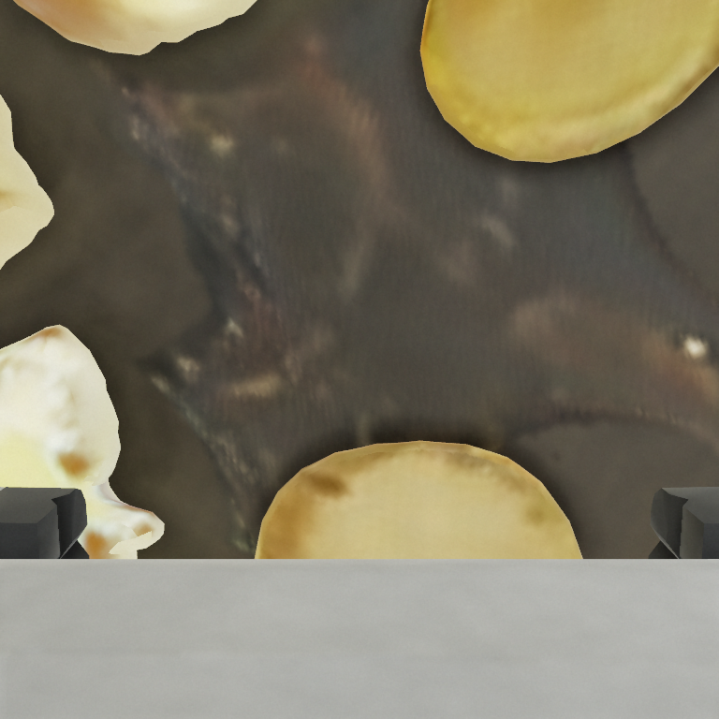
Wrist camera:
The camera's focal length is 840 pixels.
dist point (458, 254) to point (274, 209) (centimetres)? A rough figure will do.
~5 cm
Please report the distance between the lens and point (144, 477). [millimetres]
~218 mm
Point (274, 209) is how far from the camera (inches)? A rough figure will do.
~8 in
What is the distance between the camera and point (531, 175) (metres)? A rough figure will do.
~0.21 m
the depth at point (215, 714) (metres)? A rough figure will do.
~0.04 m
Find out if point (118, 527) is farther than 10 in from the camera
nope
